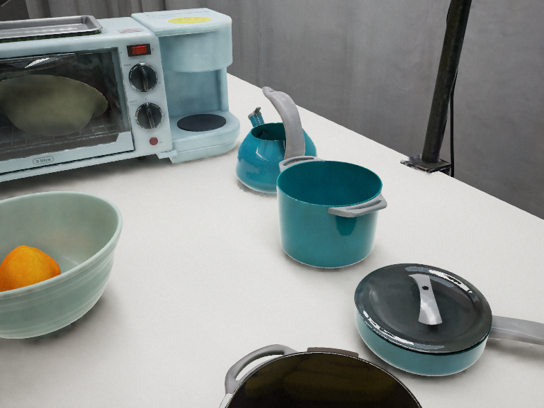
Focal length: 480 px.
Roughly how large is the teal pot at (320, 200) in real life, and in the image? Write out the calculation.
Real size: about 10.6 cm
Edges: (277, 205), (377, 222)
Apparent size = sqrt((377 - 277)^2 + (222 - 205)^2) = 101 px
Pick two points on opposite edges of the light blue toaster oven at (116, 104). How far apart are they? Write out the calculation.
Real size: about 22.5 cm
Edges: (107, 18), (122, 159)
Apparent size = sqrt((122 - 107)^2 + (159 - 18)^2) = 142 px
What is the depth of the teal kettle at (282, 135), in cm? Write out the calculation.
Real size: about 12.8 cm
Edges: (266, 192), (293, 100)
Apparent size = sqrt((293 - 266)^2 + (192 - 100)^2) = 96 px
Depth = focal length * real size / apparent size = 480 * 12.8 / 96 = 64.0 cm
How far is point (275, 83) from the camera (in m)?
1.475
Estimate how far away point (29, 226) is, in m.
0.486
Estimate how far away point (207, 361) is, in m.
0.402
